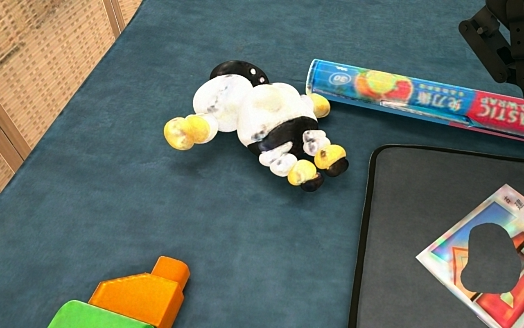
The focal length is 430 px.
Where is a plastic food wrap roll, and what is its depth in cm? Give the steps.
Location: (448, 107)
Endpoints: (413, 117), (421, 79)
Size in the image = sqrt((421 - 413)**2 + (117 - 79)**2) = 39 px
Physical size ~ 4.4 cm
Distance = focal length * physical size / size in the image = 430 * 4.4 / 39 = 48.5 cm
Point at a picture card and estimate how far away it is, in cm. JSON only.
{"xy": [501, 314], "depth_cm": 35.1}
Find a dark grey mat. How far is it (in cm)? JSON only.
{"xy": [397, 193], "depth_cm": 43.3}
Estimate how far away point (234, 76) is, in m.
0.452
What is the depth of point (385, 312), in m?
0.355
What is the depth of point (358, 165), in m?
0.467
